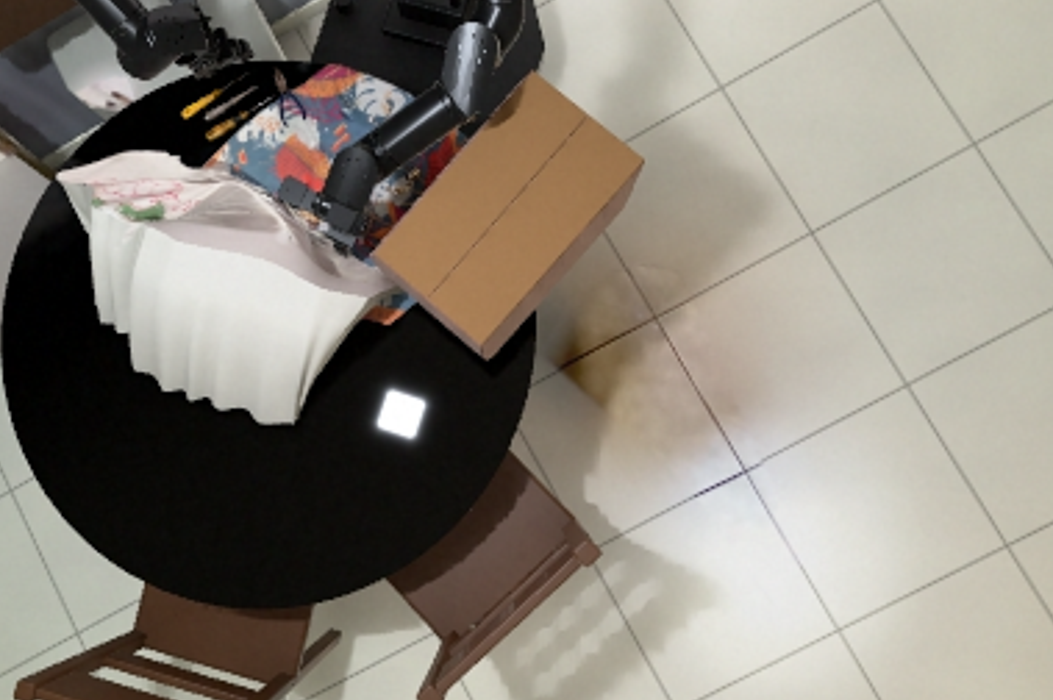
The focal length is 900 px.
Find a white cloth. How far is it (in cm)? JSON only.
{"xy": [245, 298], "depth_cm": 163.4}
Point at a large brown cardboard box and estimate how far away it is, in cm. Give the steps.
Location: (562, 159)
Edge pixels: (427, 310), (594, 119)
Size in the image = √((594 - 427)² + (310 - 119)²) = 254 px
Actual size ≈ 40.9 cm
Depth = focal length × actual size / size in the image = 900 × 40.9 / 254 = 144.9 cm
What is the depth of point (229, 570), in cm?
180.3
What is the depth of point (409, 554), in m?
1.75
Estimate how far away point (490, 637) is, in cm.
150.2
